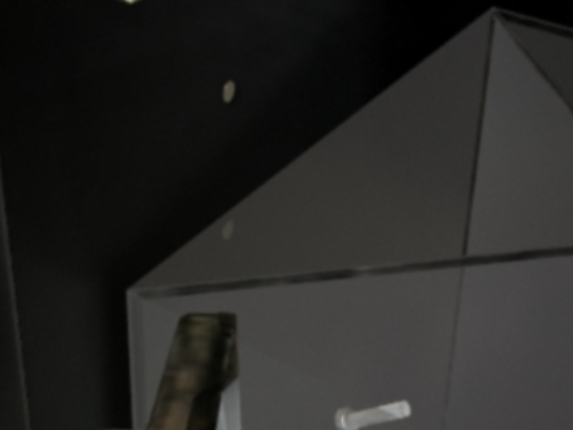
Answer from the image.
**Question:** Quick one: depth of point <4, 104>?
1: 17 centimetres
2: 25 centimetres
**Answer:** 1

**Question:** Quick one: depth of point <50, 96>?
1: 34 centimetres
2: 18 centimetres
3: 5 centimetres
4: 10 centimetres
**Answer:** 2

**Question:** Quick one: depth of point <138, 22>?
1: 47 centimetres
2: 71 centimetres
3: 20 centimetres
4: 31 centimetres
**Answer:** 3

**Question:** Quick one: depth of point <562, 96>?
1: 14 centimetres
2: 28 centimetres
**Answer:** 2

